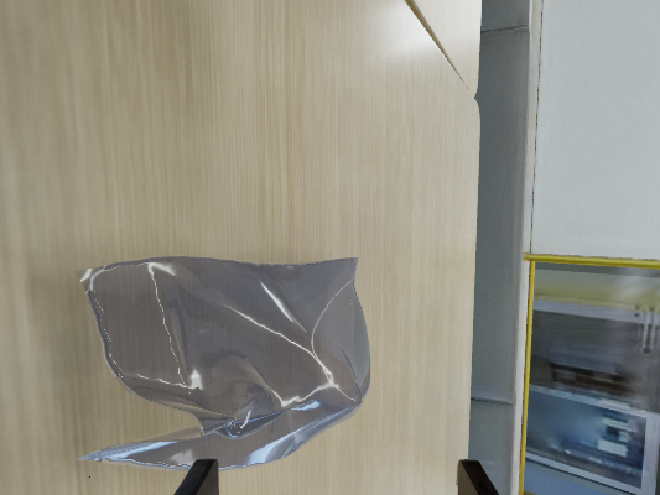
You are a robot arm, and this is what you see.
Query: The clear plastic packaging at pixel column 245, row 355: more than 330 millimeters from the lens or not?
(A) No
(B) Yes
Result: (A) No
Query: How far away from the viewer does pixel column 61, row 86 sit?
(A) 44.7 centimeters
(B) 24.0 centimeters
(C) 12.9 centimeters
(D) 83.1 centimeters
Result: (C) 12.9 centimeters
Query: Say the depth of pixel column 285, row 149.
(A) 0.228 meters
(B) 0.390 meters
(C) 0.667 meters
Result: (A) 0.228 meters
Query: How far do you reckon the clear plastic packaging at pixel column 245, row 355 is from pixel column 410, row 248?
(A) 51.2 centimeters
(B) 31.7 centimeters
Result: (B) 31.7 centimeters
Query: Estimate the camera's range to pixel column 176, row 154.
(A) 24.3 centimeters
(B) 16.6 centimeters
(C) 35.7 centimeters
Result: (B) 16.6 centimeters
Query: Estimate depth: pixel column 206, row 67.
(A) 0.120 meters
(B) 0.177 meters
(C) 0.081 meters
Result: (B) 0.177 meters
